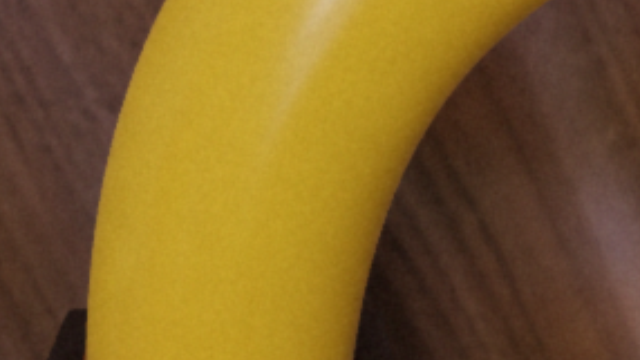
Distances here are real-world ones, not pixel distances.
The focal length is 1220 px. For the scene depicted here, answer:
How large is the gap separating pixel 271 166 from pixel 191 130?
1.1cm

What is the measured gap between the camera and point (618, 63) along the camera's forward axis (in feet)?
0.93

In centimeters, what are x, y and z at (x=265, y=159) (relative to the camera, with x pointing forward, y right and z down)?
(14.2, -0.6, -0.2)

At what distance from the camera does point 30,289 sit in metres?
0.27

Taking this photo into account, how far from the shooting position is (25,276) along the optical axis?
268mm

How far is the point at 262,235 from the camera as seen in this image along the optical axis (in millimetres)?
145

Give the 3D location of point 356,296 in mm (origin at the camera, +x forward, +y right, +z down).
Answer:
(157, 5, 15)

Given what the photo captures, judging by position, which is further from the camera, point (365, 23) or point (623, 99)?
point (623, 99)

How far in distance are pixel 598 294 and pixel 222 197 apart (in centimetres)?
17.4

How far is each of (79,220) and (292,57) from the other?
138 mm

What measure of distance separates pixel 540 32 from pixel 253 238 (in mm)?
151

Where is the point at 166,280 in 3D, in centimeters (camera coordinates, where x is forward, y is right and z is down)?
(14.7, -1.9, 1.2)

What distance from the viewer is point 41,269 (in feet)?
0.88

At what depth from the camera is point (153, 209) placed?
0.482ft

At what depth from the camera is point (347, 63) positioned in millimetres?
141

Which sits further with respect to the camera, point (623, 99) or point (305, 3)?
point (623, 99)

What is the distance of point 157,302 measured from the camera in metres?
0.15

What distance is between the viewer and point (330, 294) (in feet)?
0.50

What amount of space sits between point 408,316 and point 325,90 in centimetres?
15.4
